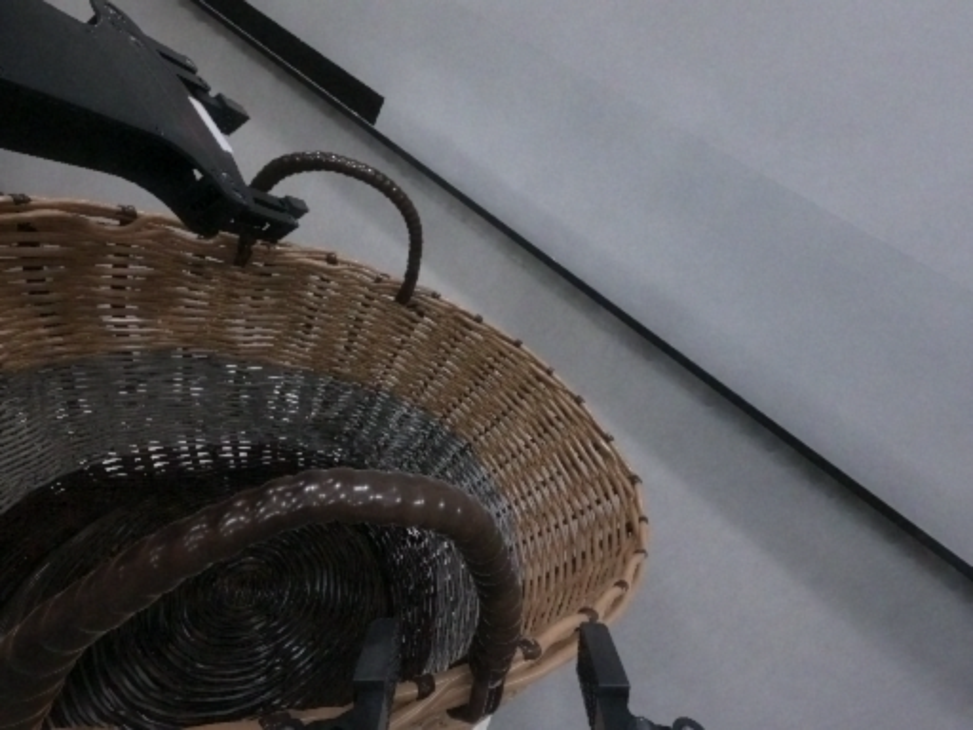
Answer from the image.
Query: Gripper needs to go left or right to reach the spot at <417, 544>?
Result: Left.
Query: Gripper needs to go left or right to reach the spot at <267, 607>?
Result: Left.
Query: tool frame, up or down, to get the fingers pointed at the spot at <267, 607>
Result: Down.
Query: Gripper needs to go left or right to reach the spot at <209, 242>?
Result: Left.
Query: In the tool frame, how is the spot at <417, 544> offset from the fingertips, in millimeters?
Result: Left: 80 millimeters; down: 194 millimeters; forward: 294 millimeters.
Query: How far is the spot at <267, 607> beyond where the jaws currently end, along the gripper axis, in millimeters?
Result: 201 millimeters.
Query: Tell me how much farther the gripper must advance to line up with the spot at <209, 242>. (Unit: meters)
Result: 0.189 meters.
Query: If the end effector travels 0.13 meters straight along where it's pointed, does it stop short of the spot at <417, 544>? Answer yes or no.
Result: Yes.
